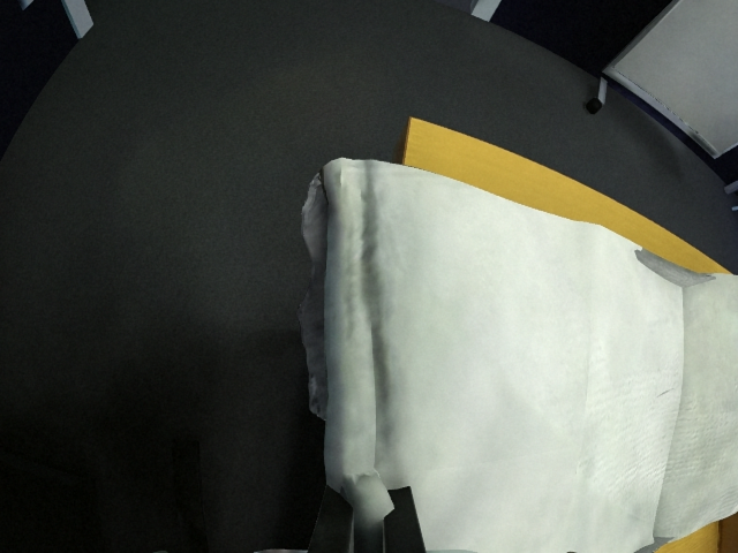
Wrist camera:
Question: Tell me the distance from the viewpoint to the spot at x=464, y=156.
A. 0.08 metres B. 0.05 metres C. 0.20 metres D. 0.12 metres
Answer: C

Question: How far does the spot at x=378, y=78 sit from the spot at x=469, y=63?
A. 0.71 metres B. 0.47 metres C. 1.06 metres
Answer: B

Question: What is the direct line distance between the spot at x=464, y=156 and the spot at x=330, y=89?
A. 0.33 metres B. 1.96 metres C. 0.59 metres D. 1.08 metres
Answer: D

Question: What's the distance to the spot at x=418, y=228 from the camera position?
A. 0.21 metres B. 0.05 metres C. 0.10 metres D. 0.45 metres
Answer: C

